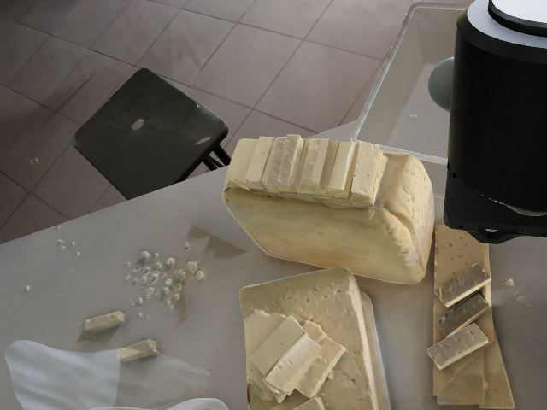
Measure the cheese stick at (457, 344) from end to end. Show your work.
Real span ≈ 5.0 cm
Edges: (432, 360), (481, 331)
Apparent span = √((481 − 432)² + (360 − 331)²) = 57 px
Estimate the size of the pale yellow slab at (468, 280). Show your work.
Real span ≈ 4.9 cm
Edges: (439, 298), (485, 271)
Apparent span = √((485 − 439)² + (298 − 271)²) = 53 px
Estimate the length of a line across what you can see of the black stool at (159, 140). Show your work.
Real span ≈ 27.6 cm
Edges: (114, 187), (198, 101)
Apparent span = √((198 − 114)² + (187 − 101)²) = 120 px
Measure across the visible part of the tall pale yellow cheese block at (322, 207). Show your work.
Real span ≈ 19.8 cm
Edges: (222, 195), (434, 222)
Apparent span = √((434 − 222)² + (222 − 195)²) = 214 px
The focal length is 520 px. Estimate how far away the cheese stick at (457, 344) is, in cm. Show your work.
Distance from the camera = focal length × real span ÷ apparent span = 520 × 5.0 ÷ 57 = 45.6 cm
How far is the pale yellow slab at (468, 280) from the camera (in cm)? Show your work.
Distance from the camera = focal length × real span ÷ apparent span = 520 × 4.9 ÷ 53 = 48.1 cm
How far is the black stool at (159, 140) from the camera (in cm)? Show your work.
Distance from the camera = focal length × real span ÷ apparent span = 520 × 27.6 ÷ 120 = 119.6 cm
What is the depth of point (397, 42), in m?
0.562
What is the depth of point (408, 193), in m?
0.431
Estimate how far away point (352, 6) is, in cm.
183.8
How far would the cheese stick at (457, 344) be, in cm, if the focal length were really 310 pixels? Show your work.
Distance from the camera = focal length × real span ÷ apparent span = 310 × 5.0 ÷ 57 = 27.2 cm
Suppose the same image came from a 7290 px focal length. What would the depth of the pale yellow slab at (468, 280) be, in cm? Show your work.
Distance from the camera = focal length × real span ÷ apparent span = 7290 × 4.9 ÷ 53 = 674.0 cm
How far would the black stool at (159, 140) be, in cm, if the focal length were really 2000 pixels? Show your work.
Distance from the camera = focal length × real span ÷ apparent span = 2000 × 27.6 ÷ 120 = 460.0 cm
